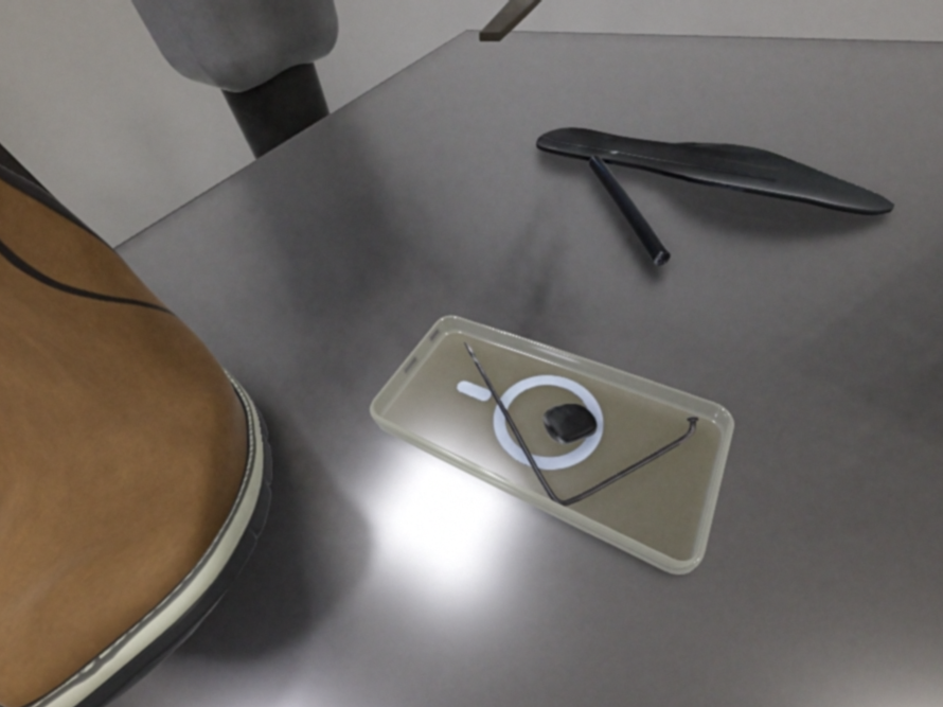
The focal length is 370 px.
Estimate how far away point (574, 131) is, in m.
0.36
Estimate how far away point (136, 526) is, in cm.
11.7
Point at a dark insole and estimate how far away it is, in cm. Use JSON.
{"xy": [832, 191], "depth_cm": 26.7}
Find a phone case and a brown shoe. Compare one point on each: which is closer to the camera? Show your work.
Phone case: pixel (412, 407), depth ≈ 20.0 cm
Brown shoe: pixel (120, 544), depth ≈ 11.2 cm
Depths: 11.2 < 20.0
Closer to the camera: brown shoe
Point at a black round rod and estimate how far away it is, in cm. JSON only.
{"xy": [648, 234], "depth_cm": 25.0}
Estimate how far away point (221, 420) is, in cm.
15.4
